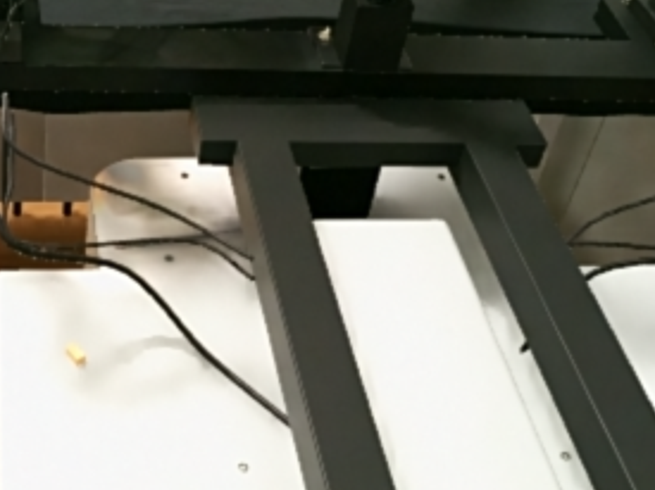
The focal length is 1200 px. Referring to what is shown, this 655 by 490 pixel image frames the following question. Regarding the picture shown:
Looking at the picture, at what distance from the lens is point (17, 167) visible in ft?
6.019

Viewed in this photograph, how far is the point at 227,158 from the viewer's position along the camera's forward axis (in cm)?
90.1

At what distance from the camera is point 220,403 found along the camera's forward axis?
872 millimetres

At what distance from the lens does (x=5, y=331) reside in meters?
0.881

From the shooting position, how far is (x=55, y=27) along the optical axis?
0.911m

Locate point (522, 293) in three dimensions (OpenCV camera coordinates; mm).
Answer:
(132, 33, 850)

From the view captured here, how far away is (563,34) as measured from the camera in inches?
44.53

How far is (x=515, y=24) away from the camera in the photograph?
3.697 ft

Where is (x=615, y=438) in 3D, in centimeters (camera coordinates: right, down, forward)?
(16.8, 11.5, 74.3)

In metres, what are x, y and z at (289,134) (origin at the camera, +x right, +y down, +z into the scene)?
(-0.029, -0.084, 0.909)

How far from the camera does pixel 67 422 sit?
2.726 feet

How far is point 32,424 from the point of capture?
0.823 m

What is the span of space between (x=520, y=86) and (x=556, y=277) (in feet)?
0.698
